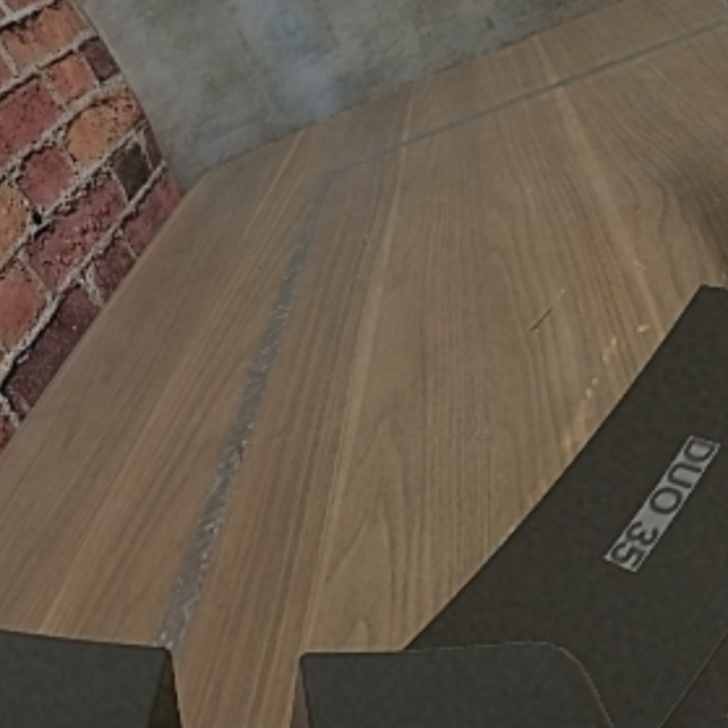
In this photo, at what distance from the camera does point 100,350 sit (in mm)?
665

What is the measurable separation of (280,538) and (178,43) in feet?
2.615

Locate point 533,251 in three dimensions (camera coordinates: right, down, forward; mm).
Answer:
(113, -72, 472)

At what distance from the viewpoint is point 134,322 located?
26.95 inches

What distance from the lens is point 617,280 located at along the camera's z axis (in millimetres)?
407

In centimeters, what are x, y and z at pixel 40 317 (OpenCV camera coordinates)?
(-32.0, -4.1, 67.6)

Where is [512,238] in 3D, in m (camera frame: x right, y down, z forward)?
(0.104, -0.085, 0.497)

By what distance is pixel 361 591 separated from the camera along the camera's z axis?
0.316 meters

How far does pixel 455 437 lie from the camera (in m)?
0.370

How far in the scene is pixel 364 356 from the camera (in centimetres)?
46.6

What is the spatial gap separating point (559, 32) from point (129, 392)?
0.666m

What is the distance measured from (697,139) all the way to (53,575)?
527 millimetres

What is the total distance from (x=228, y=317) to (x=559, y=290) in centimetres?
28.8

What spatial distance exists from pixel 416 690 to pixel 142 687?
0.68 inches

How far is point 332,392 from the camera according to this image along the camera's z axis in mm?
449

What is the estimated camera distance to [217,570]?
363mm

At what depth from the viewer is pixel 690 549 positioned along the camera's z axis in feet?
0.656
